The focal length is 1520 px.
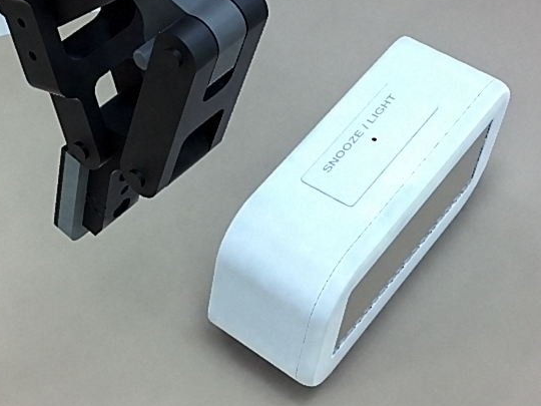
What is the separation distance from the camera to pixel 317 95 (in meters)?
0.657

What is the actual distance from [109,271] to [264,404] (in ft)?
0.264

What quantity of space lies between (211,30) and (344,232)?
0.210 m

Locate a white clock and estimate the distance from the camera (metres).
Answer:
(352, 185), 0.536 metres

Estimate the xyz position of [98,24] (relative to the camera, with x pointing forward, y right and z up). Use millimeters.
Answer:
(368, -42, 43)

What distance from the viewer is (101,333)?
0.565 meters

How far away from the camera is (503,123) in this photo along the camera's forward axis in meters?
0.665

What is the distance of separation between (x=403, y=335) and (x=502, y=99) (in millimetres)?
98

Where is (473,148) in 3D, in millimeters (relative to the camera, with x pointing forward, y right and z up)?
(589, 78, 21)

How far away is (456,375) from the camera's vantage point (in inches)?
22.81

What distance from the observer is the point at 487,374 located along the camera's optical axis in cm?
58.2

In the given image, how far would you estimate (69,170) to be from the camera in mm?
384

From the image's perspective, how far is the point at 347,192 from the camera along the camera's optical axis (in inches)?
21.02

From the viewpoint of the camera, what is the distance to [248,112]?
2.117 ft
